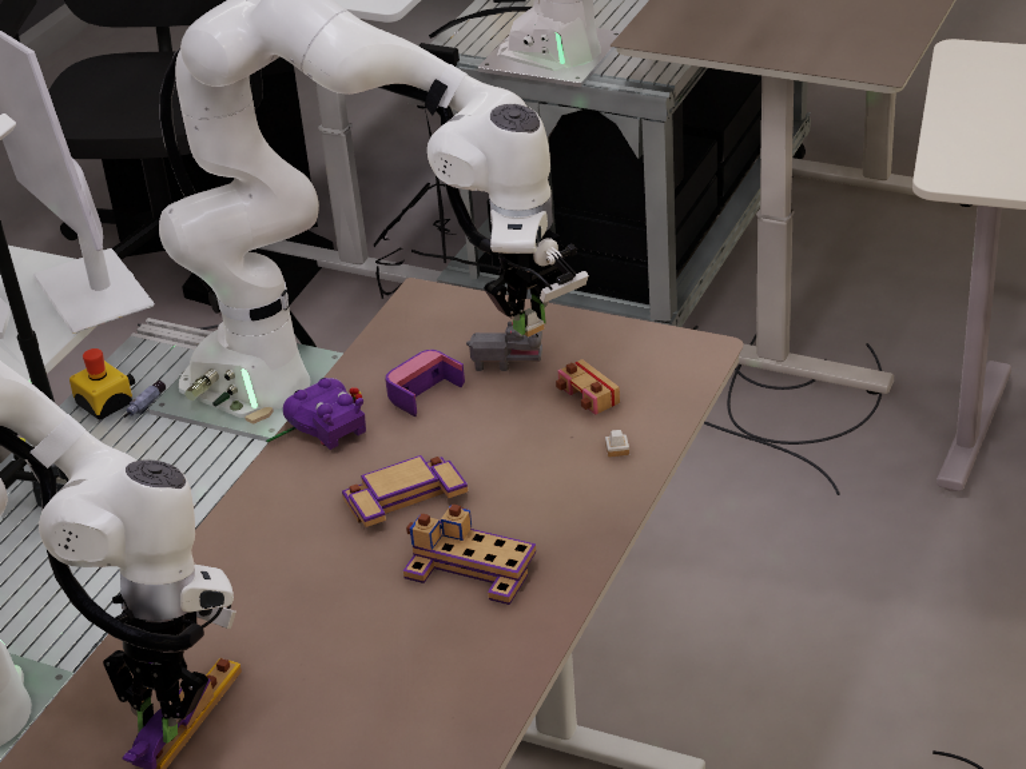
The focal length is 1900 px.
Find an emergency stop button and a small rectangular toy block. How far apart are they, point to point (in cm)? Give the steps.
Emergency stop button: pixel (98, 381), depth ~ 318.0 cm
Small rectangular toy block: pixel (373, 513), depth ~ 268.0 cm
Offset across the image ~ 53.2 cm
Depth offset = 318.0 - 268.0 = 50.0 cm
Distance = sqrt(offset across the image**2 + depth offset**2) = sqrt(53.2**2 + 50.0**2) = 73.0 cm
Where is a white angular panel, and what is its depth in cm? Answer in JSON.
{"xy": [44, 175], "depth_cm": 313.3}
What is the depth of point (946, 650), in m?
3.636
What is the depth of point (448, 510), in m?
2.618
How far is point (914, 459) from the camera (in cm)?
410.3
